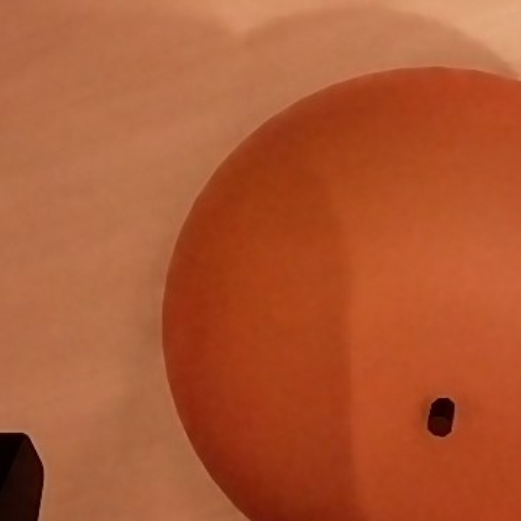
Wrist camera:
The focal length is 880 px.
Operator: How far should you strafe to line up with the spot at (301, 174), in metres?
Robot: left 0.006 meters
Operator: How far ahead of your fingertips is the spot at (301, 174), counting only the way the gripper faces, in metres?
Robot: approx. 0.011 meters
